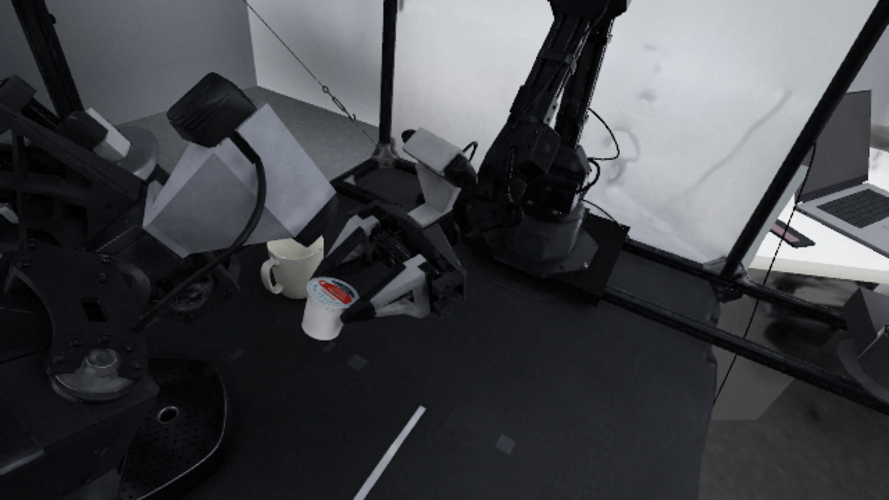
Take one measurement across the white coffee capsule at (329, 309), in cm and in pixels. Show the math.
True size: about 6.1 cm
Opposite edges: (325, 340), (334, 277)
Apparent size = sqrt((334 - 325)^2 + (340 - 277)^2) = 64 px
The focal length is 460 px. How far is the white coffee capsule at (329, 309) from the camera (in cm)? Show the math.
Depth = focal length * true size / apparent size = 460 * 6.1 / 64 = 43.8 cm
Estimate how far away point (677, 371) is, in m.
0.674
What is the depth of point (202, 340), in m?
0.619
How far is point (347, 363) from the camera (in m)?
0.618
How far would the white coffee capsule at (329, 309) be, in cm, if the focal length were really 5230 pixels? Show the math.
Depth = focal length * true size / apparent size = 5230 * 6.1 / 64 = 498.5 cm
